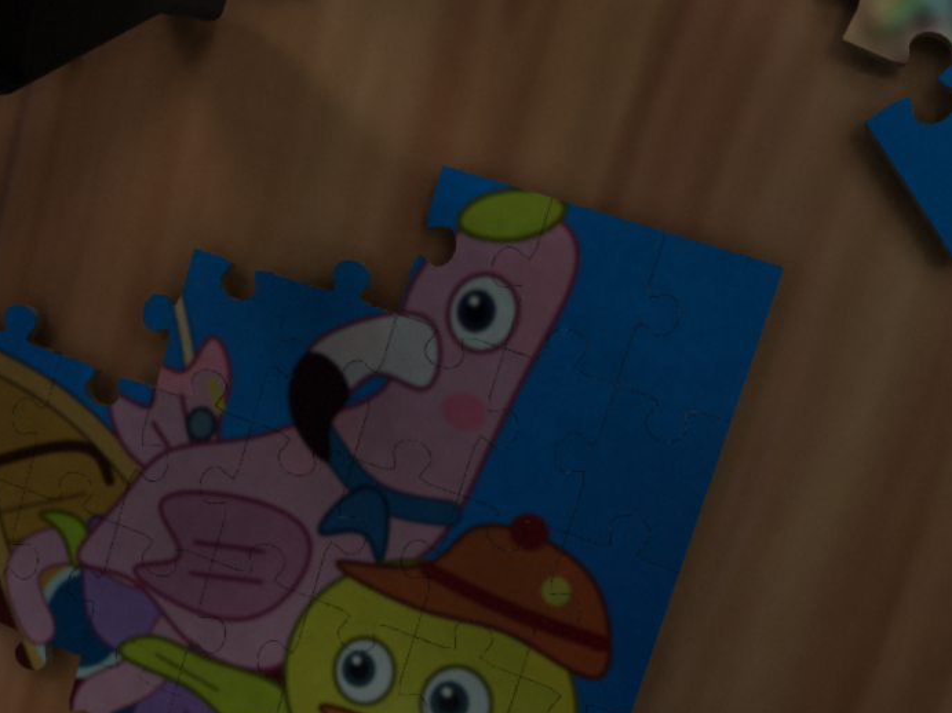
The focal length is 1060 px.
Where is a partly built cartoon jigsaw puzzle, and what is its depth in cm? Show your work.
Location: (404, 664)
Opposite edges: (16, 523), (552, 578)
Size in pixels = √((552 − 16)² + (578 − 523)²) = 539 px
Real size ≈ 7.8 cm
Distance from the camera = focal length × real size / size in pixels = 1060 × 7.8 / 539 = 15.3 cm
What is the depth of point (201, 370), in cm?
14.6
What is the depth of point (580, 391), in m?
0.14
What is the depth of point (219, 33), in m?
0.14
